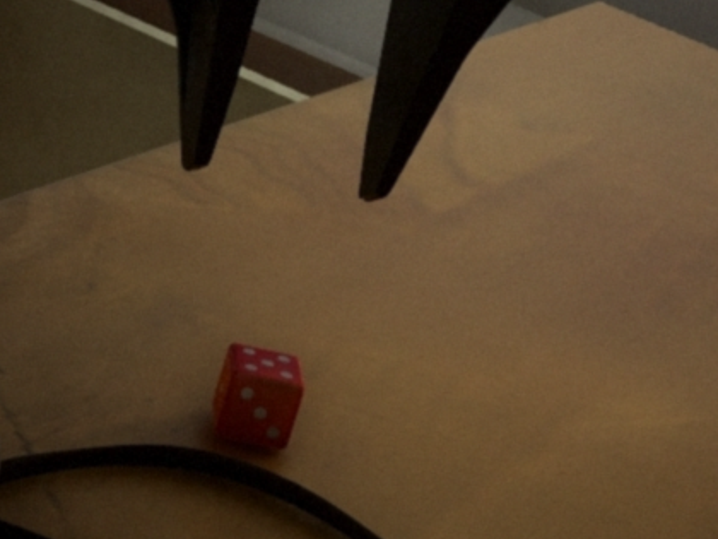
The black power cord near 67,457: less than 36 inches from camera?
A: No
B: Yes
B
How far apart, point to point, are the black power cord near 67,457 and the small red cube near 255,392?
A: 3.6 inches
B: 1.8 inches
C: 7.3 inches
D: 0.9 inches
B
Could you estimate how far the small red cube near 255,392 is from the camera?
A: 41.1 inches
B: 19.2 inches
B
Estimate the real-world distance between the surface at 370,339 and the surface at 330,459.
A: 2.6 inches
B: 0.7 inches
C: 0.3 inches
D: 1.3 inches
A
